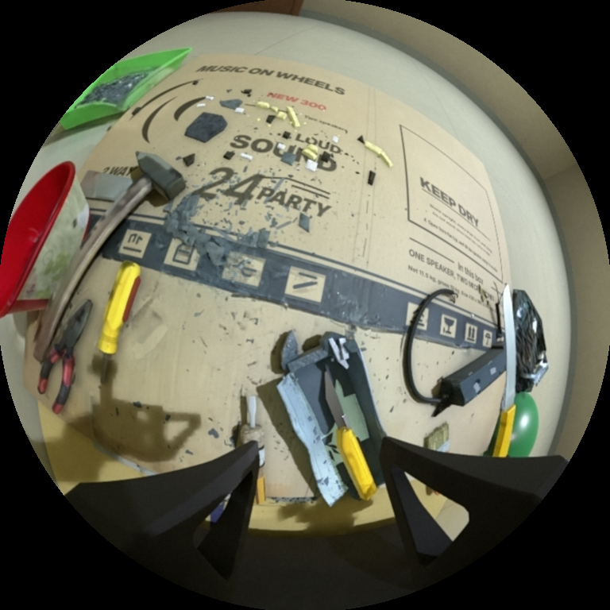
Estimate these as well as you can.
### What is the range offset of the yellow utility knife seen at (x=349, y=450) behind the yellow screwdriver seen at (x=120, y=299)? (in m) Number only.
0.04

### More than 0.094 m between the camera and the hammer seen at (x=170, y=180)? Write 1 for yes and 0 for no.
1

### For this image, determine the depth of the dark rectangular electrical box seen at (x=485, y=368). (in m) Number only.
0.27

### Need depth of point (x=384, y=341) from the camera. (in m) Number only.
0.27

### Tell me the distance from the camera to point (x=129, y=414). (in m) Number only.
0.18

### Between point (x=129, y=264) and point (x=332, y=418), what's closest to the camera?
point (x=129, y=264)

